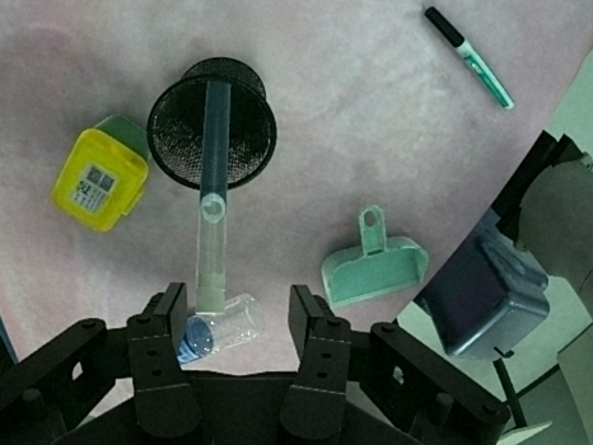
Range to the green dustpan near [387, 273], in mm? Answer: Approx. 471 mm
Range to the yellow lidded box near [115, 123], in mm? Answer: Approx. 262 mm
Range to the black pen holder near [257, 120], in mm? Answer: Approx. 312 mm
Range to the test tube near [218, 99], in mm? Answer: Approx. 250 mm
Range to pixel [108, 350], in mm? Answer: Approx. 92 mm
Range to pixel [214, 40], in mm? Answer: Approx. 264 mm
